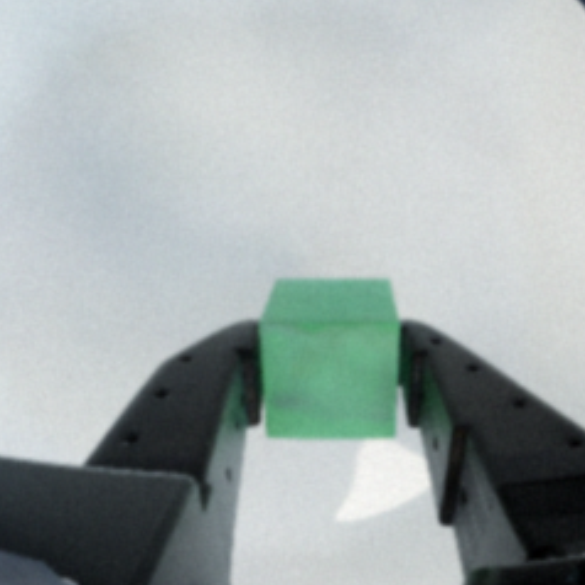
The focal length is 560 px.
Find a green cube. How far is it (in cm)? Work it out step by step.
Location: (340, 342)
Edges: (261, 358), (398, 358)
Size in pixels = 398 − 261 = 137 px
True size ≈ 2.0 cm
Depth = focal length × true size ÷ size in pixels = 560 × 2.0 ÷ 137 = 8.2 cm
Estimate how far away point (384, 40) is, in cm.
12.9
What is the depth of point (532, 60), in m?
0.118
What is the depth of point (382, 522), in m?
0.164
